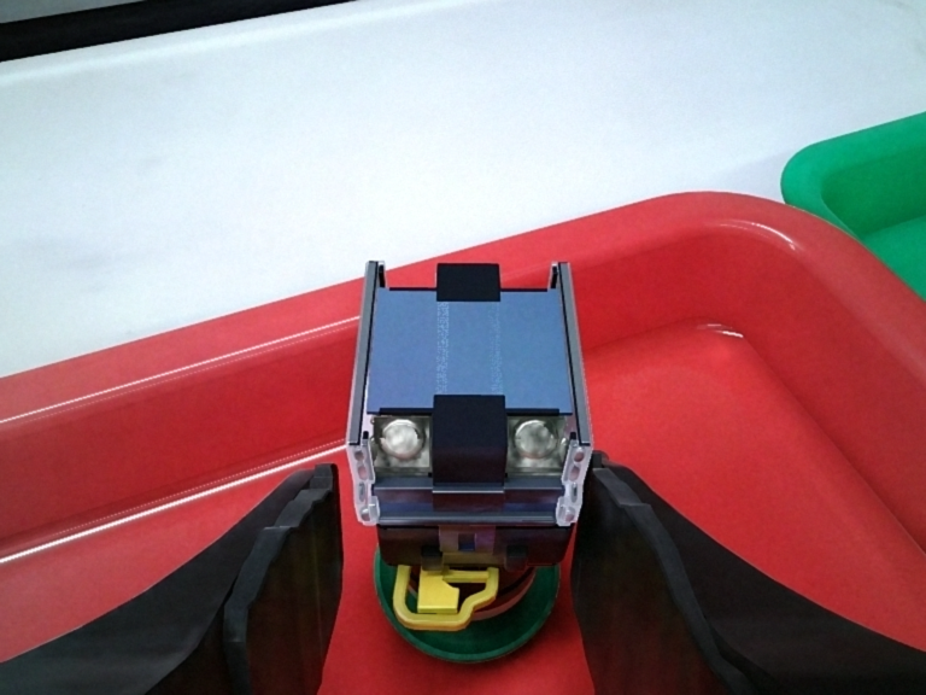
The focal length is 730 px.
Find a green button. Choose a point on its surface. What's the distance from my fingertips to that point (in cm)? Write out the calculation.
Where the fingertips would meet: at (455, 501), depth ≈ 12.2 cm
Green button: at (478, 550), depth ≈ 10.5 cm
Ahead = object depth − fingertip depth = 10.5 − 12.2 = -1.7 cm
Right of the fingertips ≈ 0.3 cm
Down from the fingertips ≈ 0.3 cm
Total distance = √(ahead² + right² + down²) = √((-1.7)² + 0.3² + 0.3²) = 1.8 cm
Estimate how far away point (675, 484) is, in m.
0.169
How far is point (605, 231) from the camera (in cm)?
17.9
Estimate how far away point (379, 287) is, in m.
0.100
